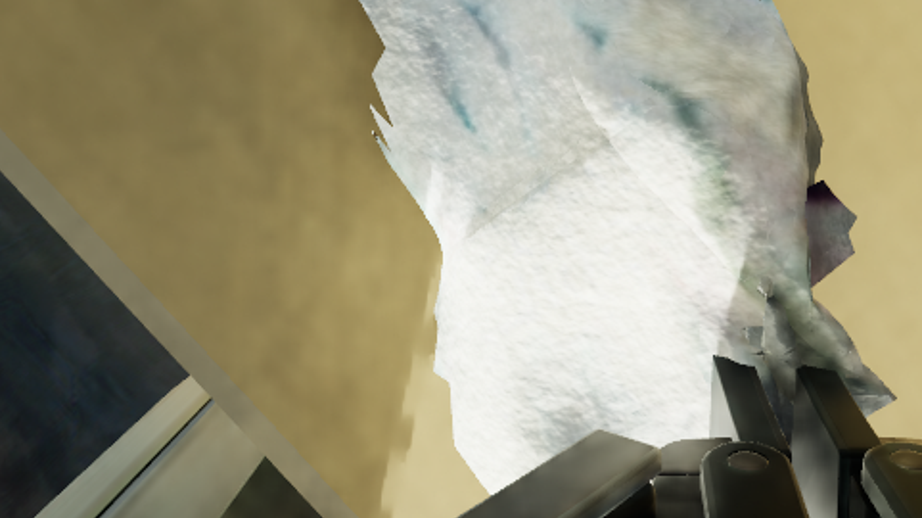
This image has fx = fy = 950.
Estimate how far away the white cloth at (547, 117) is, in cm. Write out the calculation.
True span ≈ 8.4 cm
Edges: (387, 159), (799, 53)
Span in pixels = √((799 - 387)² + (159 - 53)²) = 425 px
Depth = focal length · true span / span in pixels = 950 · 8.4 / 425 = 18.8 cm
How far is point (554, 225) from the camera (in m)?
0.169
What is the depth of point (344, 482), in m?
0.253
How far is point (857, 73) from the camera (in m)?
0.228
